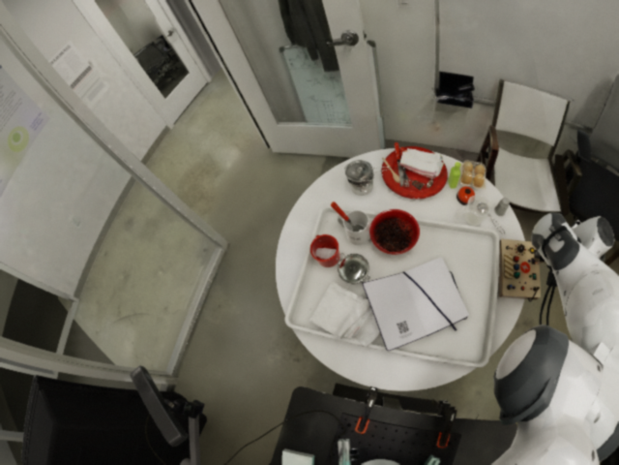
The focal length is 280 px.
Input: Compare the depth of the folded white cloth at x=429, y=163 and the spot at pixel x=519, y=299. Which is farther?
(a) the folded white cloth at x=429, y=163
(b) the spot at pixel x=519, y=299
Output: (a)
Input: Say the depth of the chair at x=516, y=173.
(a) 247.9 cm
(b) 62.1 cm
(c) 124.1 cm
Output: (c)
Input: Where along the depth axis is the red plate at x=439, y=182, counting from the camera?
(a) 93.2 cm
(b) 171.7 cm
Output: (a)
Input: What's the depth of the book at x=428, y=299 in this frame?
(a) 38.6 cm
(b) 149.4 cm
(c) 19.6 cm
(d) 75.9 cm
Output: (d)
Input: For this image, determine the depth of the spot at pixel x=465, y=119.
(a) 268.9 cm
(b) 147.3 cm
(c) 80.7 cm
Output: (b)
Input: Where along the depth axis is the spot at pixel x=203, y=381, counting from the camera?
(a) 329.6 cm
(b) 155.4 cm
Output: (b)
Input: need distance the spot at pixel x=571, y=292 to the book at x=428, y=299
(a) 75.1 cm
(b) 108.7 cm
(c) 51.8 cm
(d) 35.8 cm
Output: (c)
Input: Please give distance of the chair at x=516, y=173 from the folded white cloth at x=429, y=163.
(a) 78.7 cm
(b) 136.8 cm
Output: (a)
